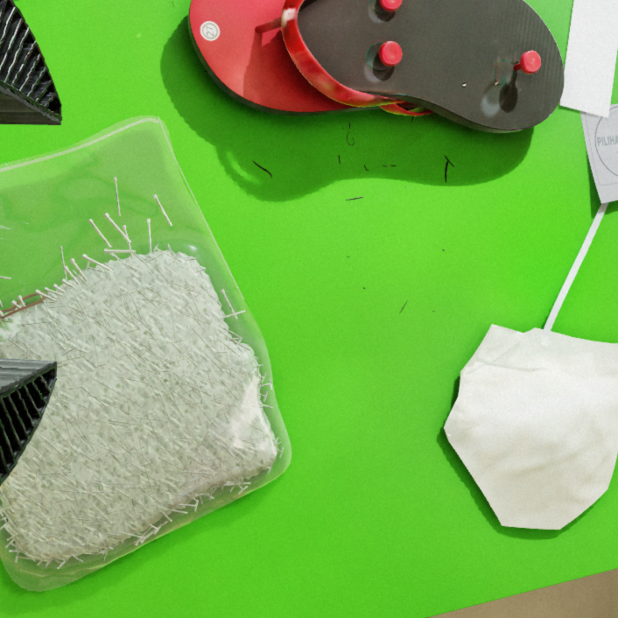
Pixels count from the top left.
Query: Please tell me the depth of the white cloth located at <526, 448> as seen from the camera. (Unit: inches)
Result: The white cloth located at <526, 448> sits about 14.2 inches away.
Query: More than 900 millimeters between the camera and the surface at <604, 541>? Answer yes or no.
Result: no
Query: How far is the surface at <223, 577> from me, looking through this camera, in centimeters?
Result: 32.6 centimeters from the camera.
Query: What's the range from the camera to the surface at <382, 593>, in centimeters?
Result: Its depth is about 35.4 centimeters.
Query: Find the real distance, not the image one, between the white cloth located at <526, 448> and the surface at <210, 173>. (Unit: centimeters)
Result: It's about 23.4 centimeters.
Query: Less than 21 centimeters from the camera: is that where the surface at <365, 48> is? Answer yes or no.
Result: no
